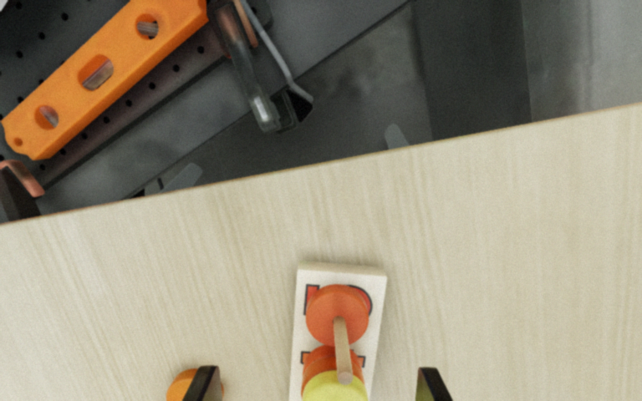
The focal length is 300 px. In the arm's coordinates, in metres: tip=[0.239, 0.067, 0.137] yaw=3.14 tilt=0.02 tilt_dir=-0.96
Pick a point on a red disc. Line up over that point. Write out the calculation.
Red disc: at (323, 300)
Going straight down, the gripper lands at: (319, 310)
Offset right in the image ≈ 0.001 m
Offset up in the image ≈ 0.007 m
Image right, in the arm's axes = (cos(yaw), sin(yaw)) = (cos(3.14), sin(3.14)) = (-1.000, 0.002)
Image up, in the arm's axes = (-sin(yaw), cos(yaw)) = (-0.002, -1.000)
Move = offset right * image right + offset up * image up = 0.001 * (-1.000, 0.002) + 0.007 * (-0.002, -1.000) = (-0.001, -0.007) m
New position = tip + move = (0.239, 0.067) + (-0.001, -0.007) = (0.238, 0.060) m
Distance to move = sqrt((-0.001)^2 + (-0.007)^2) = 0.007 m
Lined up before the move (within 0.02 m)? 0.007 < 0.02, so yes
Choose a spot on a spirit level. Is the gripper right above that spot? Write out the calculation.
Spirit level: at (63, 114)
Going straight down, the gripper lands at: (319, 310)
Offset right in the image ≈ -0.203 m
Offset up in the image ≈ 0.111 m
Image right, in the arm's axes = (cos(yaw), sin(yaw)) = (cos(3.14), sin(3.14)) = (-1.000, 0.002)
Image up, in the arm's axes = (-sin(yaw), cos(yaw)) = (-0.002, -1.000)
Move = offset right * image right + offset up * image up = -0.203 * (-1.000, 0.002) + 0.111 * (-0.002, -1.000) = (0.203, -0.111) m
New position = tip + move = (0.239, 0.067) + (0.203, -0.111) = (0.442, -0.044) m
Distance to move = sqrt(0.203^2 + (-0.111)^2) = 0.231 m
Lined up (within 0.02 m)? 0.231 >= 0.02, so no
